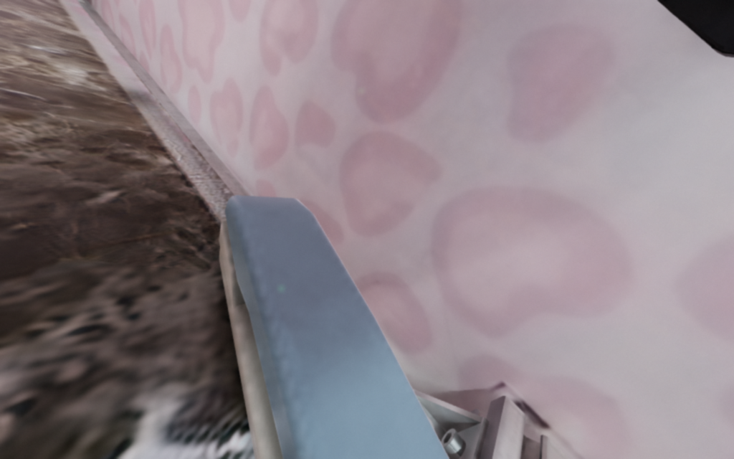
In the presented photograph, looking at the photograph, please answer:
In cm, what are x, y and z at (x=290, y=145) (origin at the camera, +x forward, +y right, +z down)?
(17.5, -5.6, -6.1)

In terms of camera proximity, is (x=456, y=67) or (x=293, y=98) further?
(x=293, y=98)

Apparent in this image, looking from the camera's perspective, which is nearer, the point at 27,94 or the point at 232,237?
the point at 232,237

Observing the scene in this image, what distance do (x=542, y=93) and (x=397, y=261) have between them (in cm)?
9.7

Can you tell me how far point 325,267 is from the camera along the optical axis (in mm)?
70

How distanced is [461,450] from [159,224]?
6.08 inches

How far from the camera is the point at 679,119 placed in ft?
0.23

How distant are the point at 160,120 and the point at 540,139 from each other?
0.696ft

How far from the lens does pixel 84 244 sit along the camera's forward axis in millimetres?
81

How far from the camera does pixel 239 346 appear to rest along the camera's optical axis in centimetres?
7.1

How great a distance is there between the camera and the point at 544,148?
0.09 meters

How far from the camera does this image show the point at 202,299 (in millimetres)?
84

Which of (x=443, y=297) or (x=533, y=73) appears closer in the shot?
(x=533, y=73)

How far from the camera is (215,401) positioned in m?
0.07

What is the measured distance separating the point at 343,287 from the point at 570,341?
0.319 feet

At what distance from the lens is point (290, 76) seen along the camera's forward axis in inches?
6.34

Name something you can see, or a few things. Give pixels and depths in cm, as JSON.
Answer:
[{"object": "light blue stapler", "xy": [277, 271], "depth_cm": 6.2}]

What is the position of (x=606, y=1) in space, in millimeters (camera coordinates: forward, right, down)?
(74, 74, -70)
